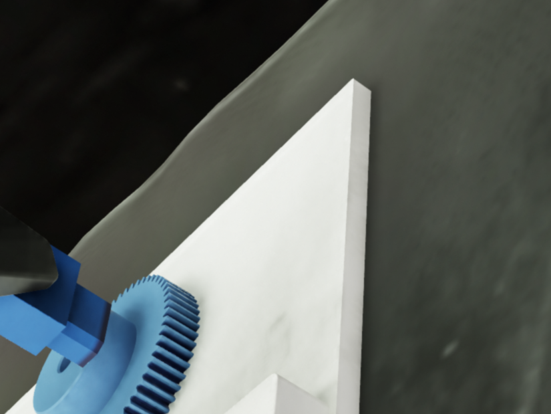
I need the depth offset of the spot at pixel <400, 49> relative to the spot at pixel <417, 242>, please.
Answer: Roughly 2.6 in farther from the camera.
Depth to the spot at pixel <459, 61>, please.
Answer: Around 14.2 in.
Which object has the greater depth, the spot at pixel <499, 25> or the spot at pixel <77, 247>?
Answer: the spot at pixel <77, 247>
